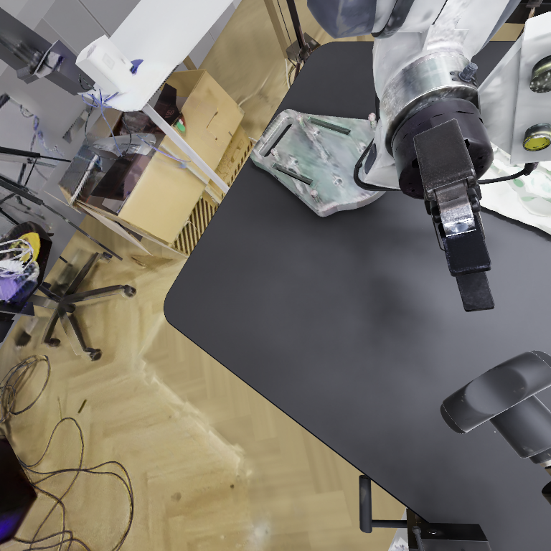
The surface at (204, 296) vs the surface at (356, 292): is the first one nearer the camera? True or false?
False.

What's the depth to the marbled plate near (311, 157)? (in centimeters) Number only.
52

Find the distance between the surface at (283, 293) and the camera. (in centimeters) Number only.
48

